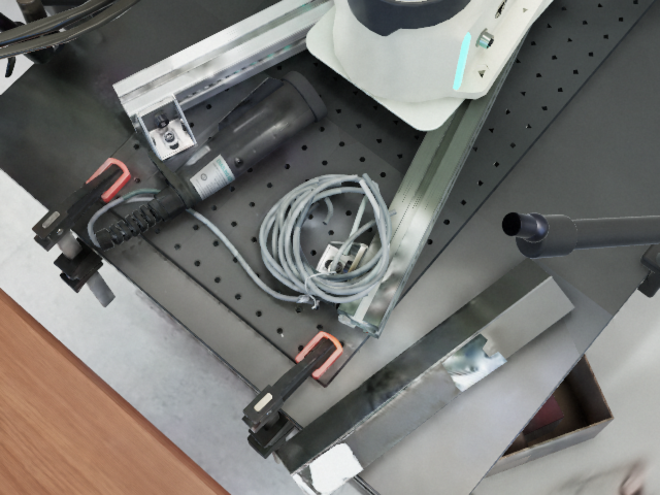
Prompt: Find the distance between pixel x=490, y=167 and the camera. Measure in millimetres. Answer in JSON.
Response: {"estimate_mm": 1019}

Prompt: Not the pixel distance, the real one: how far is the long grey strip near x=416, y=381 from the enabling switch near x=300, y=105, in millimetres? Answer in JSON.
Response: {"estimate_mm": 281}

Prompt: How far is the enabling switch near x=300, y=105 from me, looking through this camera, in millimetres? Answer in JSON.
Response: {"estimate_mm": 1017}

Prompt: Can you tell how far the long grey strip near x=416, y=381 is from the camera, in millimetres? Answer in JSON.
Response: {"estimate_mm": 942}

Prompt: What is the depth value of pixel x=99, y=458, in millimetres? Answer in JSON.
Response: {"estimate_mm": 904}

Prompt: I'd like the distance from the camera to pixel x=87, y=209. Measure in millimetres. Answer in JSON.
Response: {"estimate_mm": 1012}

